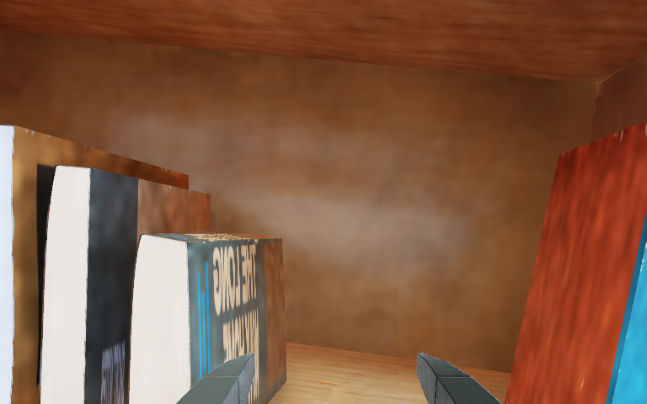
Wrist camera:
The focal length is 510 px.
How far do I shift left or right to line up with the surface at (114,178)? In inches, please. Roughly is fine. left: 5 in
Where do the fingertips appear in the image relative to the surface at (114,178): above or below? below
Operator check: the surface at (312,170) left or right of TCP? left
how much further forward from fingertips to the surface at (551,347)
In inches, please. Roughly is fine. 5 in
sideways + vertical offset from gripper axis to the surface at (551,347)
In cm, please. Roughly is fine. right: 14 cm, then down: 7 cm
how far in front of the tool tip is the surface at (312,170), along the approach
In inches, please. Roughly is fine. 14 in
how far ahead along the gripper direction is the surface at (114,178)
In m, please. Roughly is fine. 0.10 m
